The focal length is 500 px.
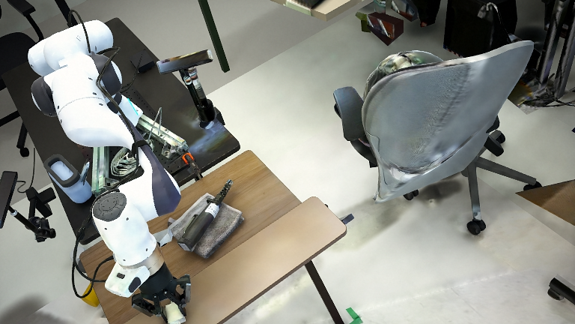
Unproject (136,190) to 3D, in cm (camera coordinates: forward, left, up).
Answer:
(105.1, 31.8, -6.1)

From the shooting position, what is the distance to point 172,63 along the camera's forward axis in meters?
1.566

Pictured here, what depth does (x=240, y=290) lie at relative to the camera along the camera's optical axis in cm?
119.4

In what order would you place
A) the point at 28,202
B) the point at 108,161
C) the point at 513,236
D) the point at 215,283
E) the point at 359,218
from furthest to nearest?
1. the point at 28,202
2. the point at 359,218
3. the point at 513,236
4. the point at 108,161
5. the point at 215,283

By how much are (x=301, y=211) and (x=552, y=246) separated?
1.269 metres

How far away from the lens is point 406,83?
145.1cm

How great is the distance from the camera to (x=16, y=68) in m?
2.314

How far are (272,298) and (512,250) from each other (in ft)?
3.293

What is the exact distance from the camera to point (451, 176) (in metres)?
2.335

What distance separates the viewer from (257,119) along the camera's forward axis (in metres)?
2.840

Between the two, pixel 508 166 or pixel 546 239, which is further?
pixel 508 166

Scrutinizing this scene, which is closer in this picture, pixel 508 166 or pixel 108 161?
pixel 108 161

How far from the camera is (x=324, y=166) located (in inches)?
99.00

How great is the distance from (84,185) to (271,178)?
0.604 metres

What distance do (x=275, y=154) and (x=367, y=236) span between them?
0.706 m

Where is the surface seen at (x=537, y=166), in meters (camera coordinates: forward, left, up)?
(2.285, -1.146, -0.022)

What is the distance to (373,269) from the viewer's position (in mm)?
2091
